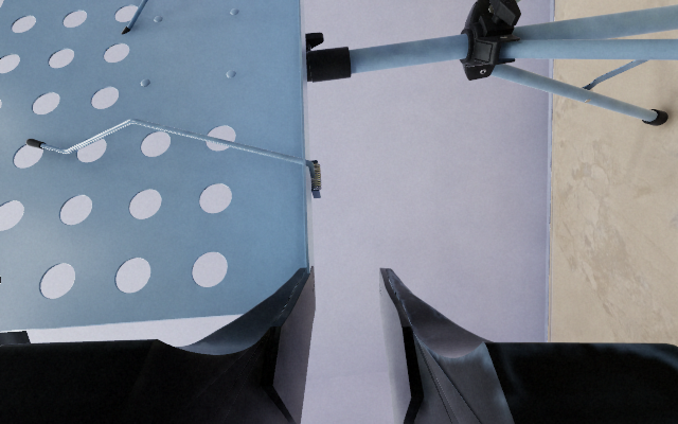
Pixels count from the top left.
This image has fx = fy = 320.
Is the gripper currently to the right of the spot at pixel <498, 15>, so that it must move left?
No

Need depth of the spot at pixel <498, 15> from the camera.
Around 24.0 cm

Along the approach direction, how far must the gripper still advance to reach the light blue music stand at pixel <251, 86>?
Around 13.5 cm

